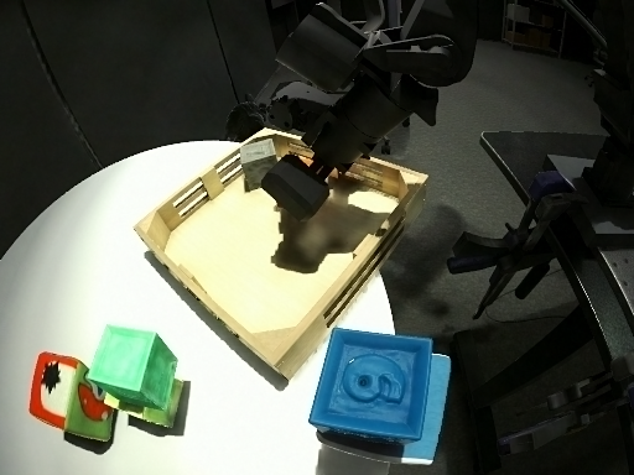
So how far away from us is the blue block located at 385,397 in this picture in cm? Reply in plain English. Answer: The camera is separated from the blue block located at 385,397 by 12.8 centimetres.
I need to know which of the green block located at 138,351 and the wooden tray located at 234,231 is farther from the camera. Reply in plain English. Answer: Depth comparison of the green block located at 138,351 and the wooden tray located at 234,231: the farther is the wooden tray.
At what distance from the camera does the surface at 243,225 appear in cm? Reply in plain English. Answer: Looking through the camera, the surface at 243,225 is about 41.0 centimetres away.
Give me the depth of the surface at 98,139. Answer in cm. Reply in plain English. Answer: The distance between the lens and the surface at 98,139 is 95.4 centimetres.
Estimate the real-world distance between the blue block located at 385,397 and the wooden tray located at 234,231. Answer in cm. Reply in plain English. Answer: The vector from the blue block located at 385,397 to the wooden tray located at 234,231 has a length of 32.5 centimetres.
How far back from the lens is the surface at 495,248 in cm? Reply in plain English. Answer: Measured from the camera, the surface at 495,248 is 32.5 centimetres away.
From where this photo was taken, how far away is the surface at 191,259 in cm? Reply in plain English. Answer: Looking through the camera, the surface at 191,259 is about 38.3 centimetres away.
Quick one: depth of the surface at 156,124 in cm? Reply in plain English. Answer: In camera coordinates, the surface at 156,124 has a depth of 133.0 centimetres.
